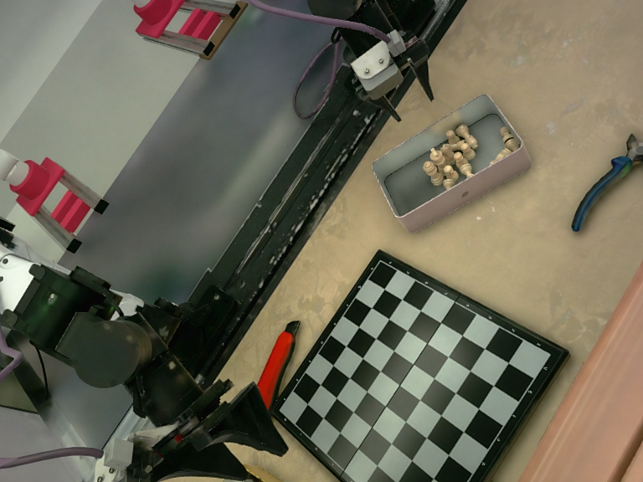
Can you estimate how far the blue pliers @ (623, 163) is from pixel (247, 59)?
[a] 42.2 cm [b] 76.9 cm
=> b
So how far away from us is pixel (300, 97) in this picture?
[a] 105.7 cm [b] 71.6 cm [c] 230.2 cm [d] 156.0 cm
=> a
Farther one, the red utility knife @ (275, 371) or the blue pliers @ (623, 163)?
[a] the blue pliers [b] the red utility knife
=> b
